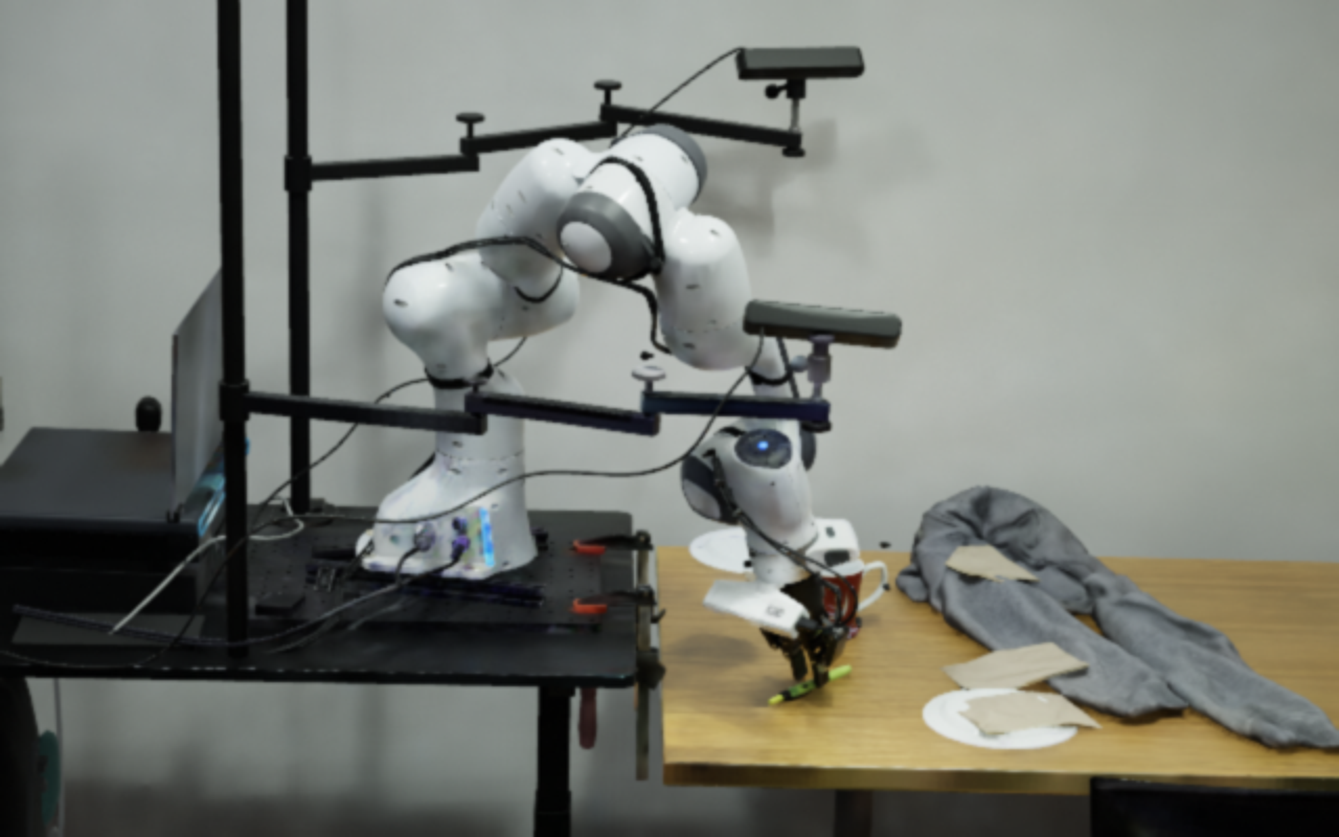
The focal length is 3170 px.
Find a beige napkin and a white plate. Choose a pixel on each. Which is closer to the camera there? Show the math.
Beige napkin: pixel (990, 557), depth: about 426.4 cm
White plate: pixel (936, 718), depth: about 384.9 cm
Compare the depths: 384.9 < 426.4
Closer: white plate
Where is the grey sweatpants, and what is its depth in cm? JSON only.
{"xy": [1172, 653], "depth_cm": 401.0}
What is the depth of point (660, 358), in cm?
447.7
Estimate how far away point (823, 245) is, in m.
4.441
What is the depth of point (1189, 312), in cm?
449.2
